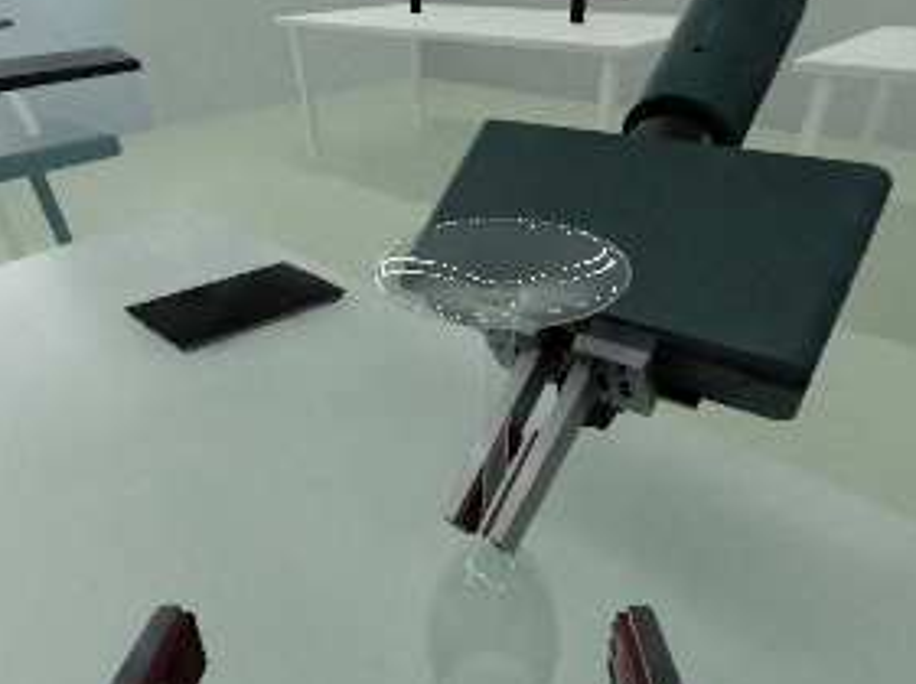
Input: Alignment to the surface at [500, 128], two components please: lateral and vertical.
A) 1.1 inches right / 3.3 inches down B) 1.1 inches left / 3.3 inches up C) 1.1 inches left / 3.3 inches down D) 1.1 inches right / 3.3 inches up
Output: D) 1.1 inches right / 3.3 inches up
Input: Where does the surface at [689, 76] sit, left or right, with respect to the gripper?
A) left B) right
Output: B) right
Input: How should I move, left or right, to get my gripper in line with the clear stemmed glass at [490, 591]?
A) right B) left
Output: A) right
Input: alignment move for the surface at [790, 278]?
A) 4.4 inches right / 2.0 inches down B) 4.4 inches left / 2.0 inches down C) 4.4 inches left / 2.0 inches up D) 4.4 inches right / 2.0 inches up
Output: D) 4.4 inches right / 2.0 inches up
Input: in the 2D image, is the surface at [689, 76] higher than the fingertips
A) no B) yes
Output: B) yes
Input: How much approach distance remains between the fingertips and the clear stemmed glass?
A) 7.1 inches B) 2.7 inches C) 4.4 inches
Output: B) 2.7 inches
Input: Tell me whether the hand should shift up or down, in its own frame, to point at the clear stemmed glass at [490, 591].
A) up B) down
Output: B) down
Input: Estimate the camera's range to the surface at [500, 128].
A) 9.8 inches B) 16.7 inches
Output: A) 9.8 inches
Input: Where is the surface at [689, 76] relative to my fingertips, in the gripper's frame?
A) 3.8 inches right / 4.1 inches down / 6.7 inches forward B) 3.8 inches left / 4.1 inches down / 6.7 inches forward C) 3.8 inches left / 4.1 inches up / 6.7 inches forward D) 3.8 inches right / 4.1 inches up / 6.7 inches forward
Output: D) 3.8 inches right / 4.1 inches up / 6.7 inches forward
